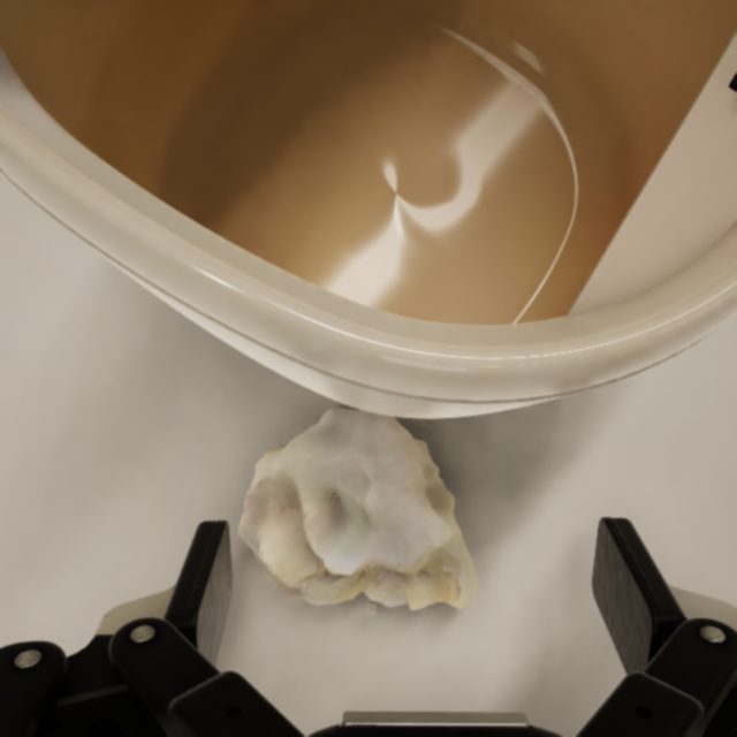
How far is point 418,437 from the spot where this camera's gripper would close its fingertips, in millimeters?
35

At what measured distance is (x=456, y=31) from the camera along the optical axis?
239mm

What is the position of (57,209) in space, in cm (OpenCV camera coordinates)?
(-3.9, -2.0, 9.8)

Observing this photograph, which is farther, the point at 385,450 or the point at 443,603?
the point at 443,603

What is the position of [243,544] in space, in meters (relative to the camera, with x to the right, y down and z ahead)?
(-0.036, 0.050, 0.227)

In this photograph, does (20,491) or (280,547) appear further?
(20,491)

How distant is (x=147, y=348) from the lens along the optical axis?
0.232 m

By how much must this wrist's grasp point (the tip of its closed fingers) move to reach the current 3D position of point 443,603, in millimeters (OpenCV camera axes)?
(11, 27, 24)

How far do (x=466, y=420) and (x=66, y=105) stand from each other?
0.437 feet

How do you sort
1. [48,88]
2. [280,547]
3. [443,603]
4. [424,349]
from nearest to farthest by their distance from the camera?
1. [424,349]
2. [48,88]
3. [280,547]
4. [443,603]

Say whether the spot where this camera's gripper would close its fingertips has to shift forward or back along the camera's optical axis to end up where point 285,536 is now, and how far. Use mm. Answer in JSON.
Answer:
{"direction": "back", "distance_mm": 19}

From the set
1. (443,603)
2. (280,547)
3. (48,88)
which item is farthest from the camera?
(443,603)

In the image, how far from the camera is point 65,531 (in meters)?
0.226

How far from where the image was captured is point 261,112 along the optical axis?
0.236m

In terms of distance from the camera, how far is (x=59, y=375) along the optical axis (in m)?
0.231

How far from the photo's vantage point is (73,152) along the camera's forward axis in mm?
99

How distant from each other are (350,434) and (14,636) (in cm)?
11.9

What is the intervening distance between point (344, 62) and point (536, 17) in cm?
5.7

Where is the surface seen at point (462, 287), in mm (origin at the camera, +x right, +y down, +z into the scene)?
(27, -24, 231)

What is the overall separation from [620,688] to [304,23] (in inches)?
7.87

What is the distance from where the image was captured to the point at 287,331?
9.4cm

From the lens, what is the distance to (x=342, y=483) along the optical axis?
18.0 cm

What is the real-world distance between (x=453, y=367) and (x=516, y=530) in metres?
0.147

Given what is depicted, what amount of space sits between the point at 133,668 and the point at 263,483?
0.210 ft

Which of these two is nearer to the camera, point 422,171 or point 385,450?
point 385,450

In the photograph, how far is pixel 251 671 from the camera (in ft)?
0.731

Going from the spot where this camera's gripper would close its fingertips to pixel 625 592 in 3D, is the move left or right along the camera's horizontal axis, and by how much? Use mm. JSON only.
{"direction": "right", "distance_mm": 43}
